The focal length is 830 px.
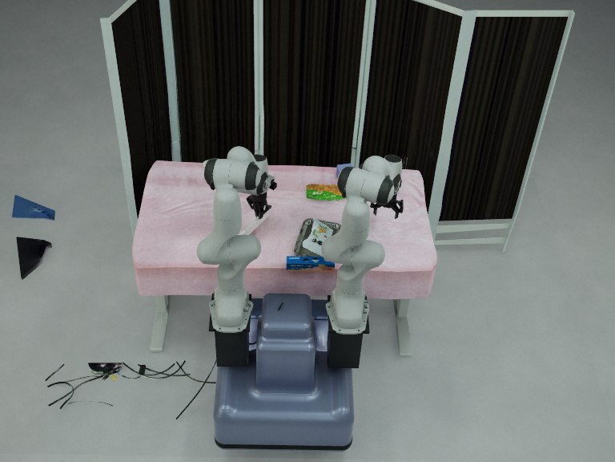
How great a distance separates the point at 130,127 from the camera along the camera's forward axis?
4080 millimetres

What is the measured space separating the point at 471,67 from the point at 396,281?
1108mm

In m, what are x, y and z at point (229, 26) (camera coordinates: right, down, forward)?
(-0.384, -1.006, 4.057)

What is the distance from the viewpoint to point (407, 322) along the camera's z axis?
174.38 inches

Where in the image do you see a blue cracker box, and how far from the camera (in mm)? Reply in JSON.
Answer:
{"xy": [295, 264], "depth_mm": 3672}

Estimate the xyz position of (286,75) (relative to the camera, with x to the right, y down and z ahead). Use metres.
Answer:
(-0.109, -0.795, 4.236)

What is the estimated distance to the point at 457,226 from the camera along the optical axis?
470.8cm

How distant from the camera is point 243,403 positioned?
3.606m

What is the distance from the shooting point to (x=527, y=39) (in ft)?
12.802

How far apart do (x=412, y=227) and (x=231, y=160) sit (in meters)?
1.149

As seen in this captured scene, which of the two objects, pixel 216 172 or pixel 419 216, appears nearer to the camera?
pixel 216 172

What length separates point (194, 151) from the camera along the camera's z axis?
4602mm

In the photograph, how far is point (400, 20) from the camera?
3.987 m

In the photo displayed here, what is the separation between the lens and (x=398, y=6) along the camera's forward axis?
395.1cm

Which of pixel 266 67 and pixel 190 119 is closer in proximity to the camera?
pixel 266 67

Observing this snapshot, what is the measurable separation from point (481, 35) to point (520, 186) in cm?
100.9

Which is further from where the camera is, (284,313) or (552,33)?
(552,33)

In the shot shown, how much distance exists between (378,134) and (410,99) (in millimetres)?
331
